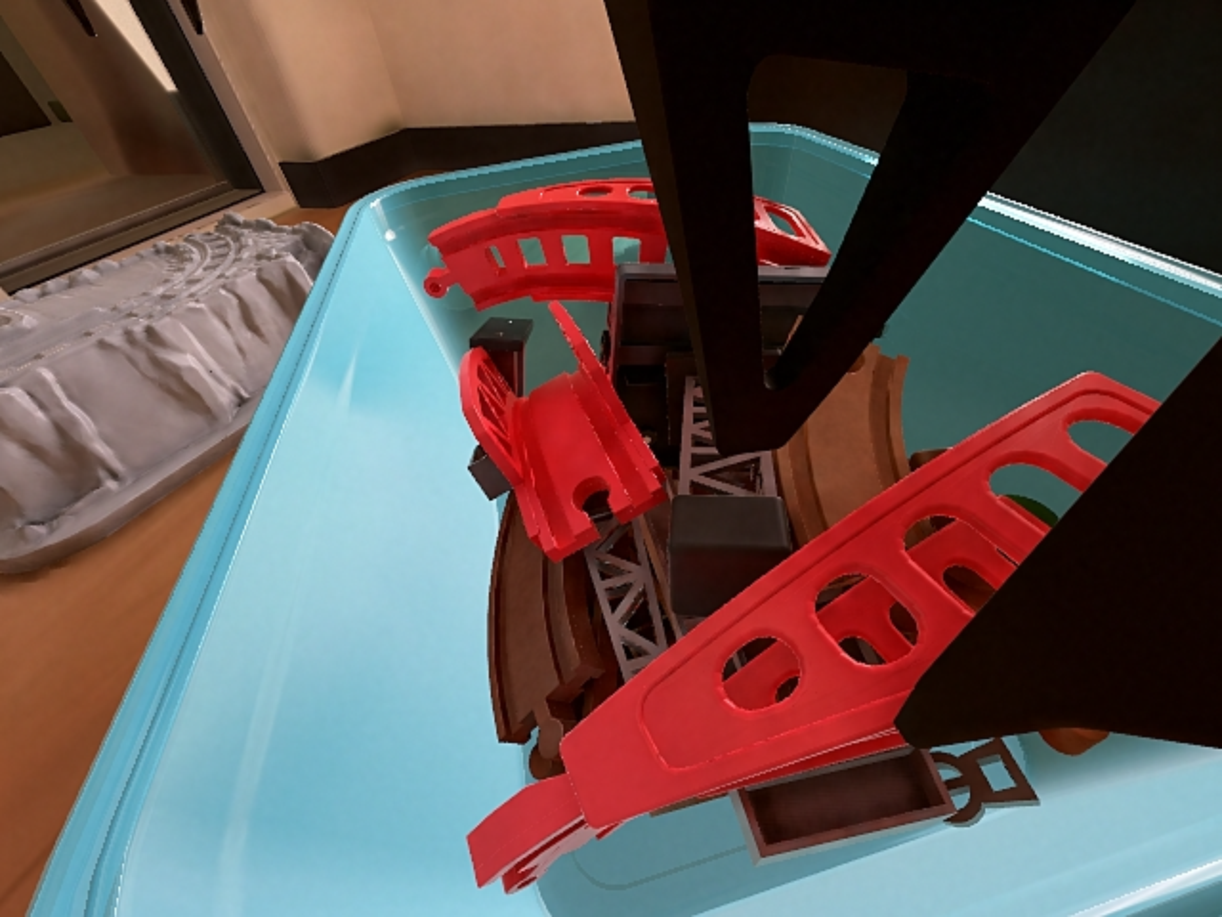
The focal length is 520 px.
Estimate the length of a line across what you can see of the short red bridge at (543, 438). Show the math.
Real size ≈ 4.5 cm
Endpoints: (498, 466), (618, 395)
Size in the image = sqrt((618 - 498)^2 + (466 - 395)^2) = 139 px
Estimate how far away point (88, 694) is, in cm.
22.3
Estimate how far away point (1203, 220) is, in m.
0.18
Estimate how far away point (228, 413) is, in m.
0.34
